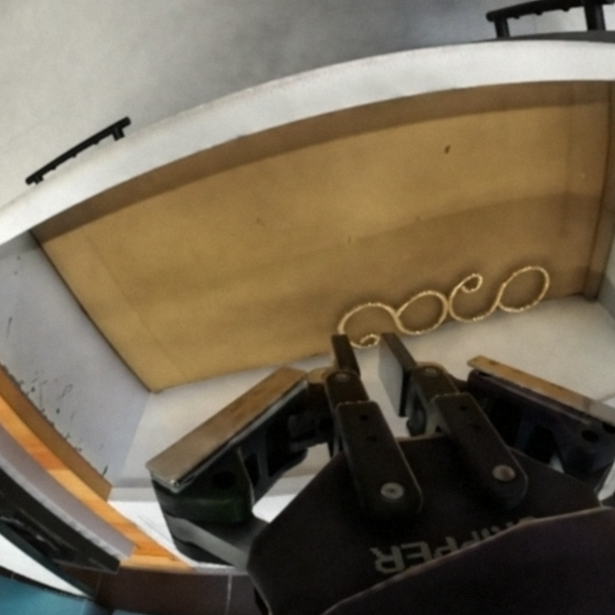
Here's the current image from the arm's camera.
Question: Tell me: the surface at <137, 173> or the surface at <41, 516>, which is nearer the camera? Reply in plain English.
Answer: Of the surface at <137, 173> and the surface at <41, 516>, nearest the camera position is the surface at <137, 173>.

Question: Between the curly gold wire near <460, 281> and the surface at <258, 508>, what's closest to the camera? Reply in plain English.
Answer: Of the curly gold wire near <460, 281> and the surface at <258, 508>, nearest the camera position is the surface at <258, 508>.

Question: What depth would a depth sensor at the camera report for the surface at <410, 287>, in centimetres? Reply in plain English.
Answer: The z-distance from the camera to the surface at <410, 287> is 21.7 centimeters.

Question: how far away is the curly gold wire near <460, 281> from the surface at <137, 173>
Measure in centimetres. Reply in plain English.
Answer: The distance of the surface at <137, 173> from the curly gold wire near <460, 281> is about 18.2 centimeters.

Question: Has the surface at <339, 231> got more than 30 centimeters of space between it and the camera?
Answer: No.

